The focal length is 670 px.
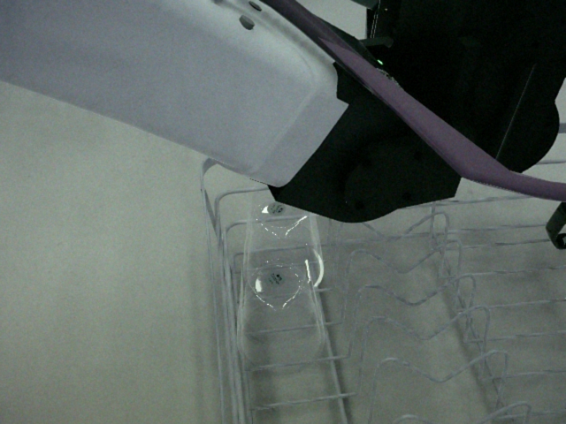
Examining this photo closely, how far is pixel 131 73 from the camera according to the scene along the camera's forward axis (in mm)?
212

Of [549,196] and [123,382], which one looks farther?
[123,382]

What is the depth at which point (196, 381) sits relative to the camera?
1.613ft

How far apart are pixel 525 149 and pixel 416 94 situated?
0.06m

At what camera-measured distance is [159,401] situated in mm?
480

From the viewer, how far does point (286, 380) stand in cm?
49.3

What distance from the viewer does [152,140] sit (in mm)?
684

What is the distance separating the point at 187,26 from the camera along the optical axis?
0.21m

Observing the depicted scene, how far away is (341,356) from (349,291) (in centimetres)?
8.7

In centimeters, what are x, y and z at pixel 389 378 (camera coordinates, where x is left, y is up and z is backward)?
(-7.8, -12.3, -49.5)

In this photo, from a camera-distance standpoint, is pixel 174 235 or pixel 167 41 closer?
pixel 167 41

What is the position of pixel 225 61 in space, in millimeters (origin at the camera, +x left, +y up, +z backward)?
(19, 49, -220)

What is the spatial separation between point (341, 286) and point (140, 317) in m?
0.16

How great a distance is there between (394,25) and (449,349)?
25.4cm

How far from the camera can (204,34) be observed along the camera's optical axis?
0.21 meters

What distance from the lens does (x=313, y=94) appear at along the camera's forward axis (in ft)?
0.77

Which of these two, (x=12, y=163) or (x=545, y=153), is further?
(x=12, y=163)
